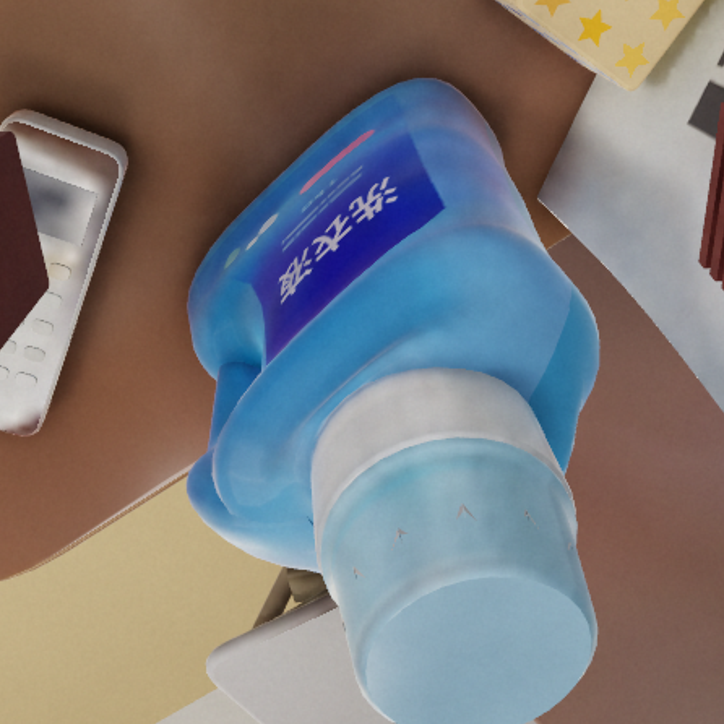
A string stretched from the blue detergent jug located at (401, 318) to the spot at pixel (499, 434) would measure 46 millimeters.
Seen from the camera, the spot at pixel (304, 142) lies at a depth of 359 millimeters.
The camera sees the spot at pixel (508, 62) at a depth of 350 millimeters.
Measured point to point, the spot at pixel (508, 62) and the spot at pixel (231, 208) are 133 millimeters apart.
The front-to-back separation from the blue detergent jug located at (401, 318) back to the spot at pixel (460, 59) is 131 millimeters.
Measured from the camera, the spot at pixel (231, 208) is 371 millimeters away.
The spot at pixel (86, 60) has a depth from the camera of 335 millimeters.
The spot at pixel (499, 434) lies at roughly 183 millimeters from the camera.
